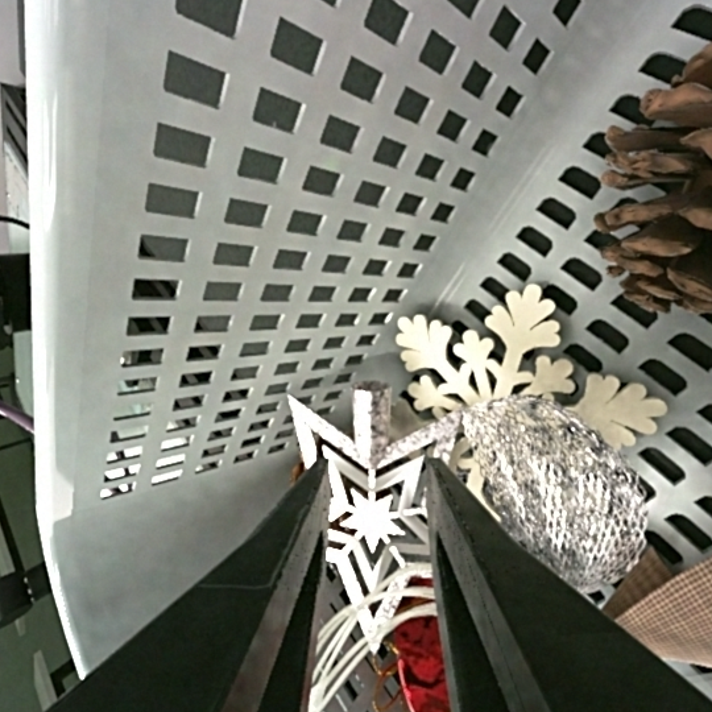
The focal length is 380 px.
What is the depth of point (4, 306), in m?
0.274
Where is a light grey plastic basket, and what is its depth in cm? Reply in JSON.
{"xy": [148, 554], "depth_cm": 13.7}
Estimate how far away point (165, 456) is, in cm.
12.2
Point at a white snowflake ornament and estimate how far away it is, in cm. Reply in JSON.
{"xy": [425, 344], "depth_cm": 12.8}
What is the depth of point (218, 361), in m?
0.104
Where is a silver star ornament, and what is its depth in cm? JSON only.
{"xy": [377, 520], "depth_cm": 12.7}
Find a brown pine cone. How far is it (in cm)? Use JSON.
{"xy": [687, 243], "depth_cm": 6.3}
